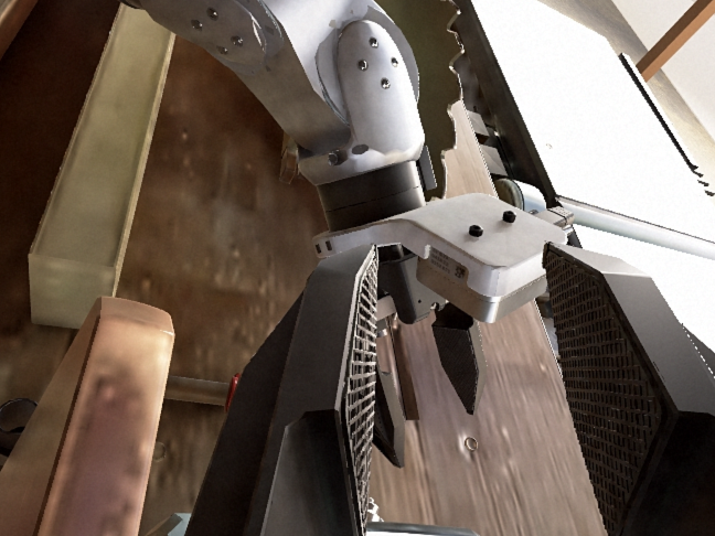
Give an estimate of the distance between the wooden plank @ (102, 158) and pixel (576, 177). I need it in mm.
560
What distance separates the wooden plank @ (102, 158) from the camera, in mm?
263
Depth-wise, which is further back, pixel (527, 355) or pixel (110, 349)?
pixel (527, 355)
